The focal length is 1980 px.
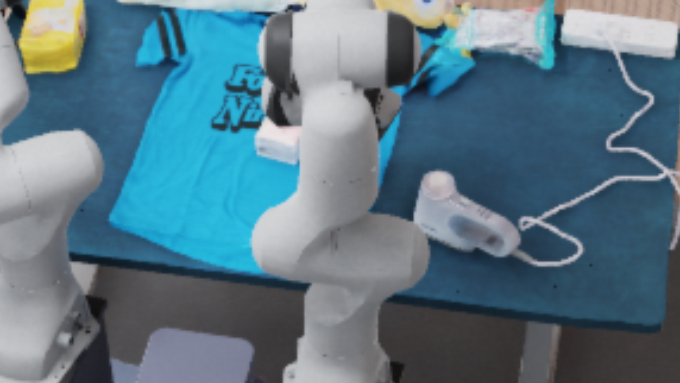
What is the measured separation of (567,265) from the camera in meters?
3.289

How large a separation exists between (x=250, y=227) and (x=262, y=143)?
0.166m

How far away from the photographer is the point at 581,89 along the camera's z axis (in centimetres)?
356.0

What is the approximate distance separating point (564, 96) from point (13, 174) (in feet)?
3.604

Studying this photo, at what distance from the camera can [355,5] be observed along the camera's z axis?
273.6 centimetres

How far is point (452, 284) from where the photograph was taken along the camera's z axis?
326.4 cm

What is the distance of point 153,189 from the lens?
11.166 feet

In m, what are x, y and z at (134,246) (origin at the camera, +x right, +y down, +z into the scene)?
(-0.345, 0.092, 3.324)

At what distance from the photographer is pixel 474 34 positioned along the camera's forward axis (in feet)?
11.848

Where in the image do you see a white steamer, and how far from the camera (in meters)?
[441,217], 3.290 meters

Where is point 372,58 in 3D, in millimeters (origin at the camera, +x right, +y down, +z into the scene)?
(43, -178, 2648)

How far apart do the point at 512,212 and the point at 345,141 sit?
780mm

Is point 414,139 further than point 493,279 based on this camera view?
Yes

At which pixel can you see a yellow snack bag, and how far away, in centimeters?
(53, 5), 361.2 centimeters

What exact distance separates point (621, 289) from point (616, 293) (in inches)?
0.52

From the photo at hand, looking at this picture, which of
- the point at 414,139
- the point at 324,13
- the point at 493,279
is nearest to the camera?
the point at 324,13

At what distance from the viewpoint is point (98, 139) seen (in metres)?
3.488

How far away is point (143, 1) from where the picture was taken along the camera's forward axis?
3.696 meters

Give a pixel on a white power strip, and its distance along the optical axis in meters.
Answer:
(574, 20), 3.636 meters
